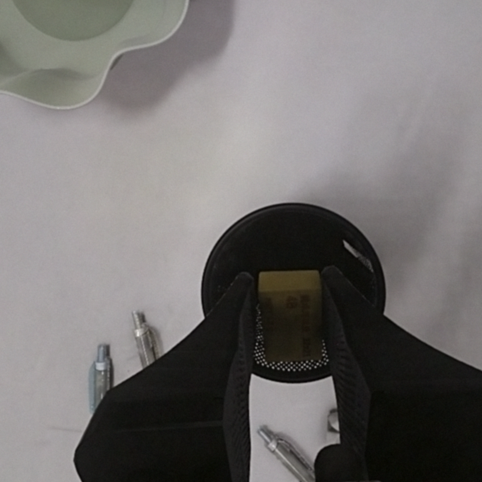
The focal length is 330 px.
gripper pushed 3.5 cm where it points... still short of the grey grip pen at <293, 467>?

yes

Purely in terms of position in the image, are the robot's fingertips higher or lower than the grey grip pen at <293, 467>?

The robot's fingertips are higher in the image.

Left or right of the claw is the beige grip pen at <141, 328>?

The beige grip pen at <141, 328>? left.

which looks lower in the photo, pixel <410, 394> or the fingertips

In the photo, pixel <410, 394> appears lower than the fingertips.

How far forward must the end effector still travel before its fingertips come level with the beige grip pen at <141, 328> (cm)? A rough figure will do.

Still 9 cm.

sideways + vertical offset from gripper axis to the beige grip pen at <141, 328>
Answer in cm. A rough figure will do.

Move 11 cm to the left and 10 cm down.

